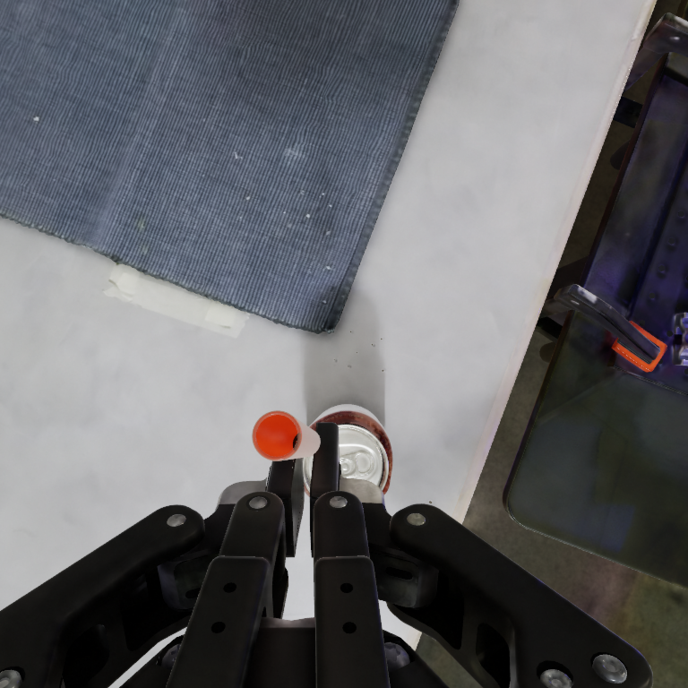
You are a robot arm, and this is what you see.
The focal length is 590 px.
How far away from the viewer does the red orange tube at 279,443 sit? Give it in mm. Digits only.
136

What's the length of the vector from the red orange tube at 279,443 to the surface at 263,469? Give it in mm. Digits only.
368

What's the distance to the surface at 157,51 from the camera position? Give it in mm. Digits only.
501

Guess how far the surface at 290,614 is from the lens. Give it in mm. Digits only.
488

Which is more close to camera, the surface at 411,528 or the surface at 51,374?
surface at 411,528

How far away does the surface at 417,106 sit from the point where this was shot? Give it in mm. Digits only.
498

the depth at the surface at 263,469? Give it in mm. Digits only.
492

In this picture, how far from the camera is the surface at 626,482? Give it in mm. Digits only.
512

